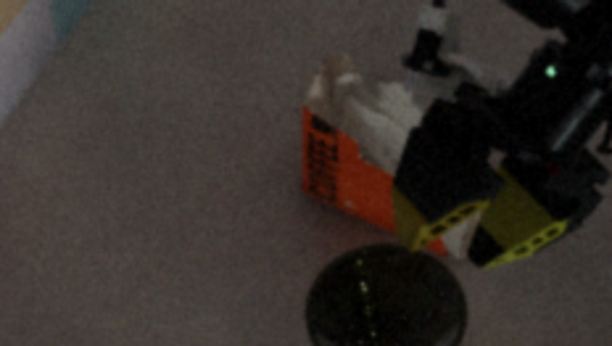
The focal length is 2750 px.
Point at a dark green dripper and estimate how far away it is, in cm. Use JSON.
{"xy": [357, 323], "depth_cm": 184.6}
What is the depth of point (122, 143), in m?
1.95
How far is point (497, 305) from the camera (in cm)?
190.0
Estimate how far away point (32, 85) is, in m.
1.97
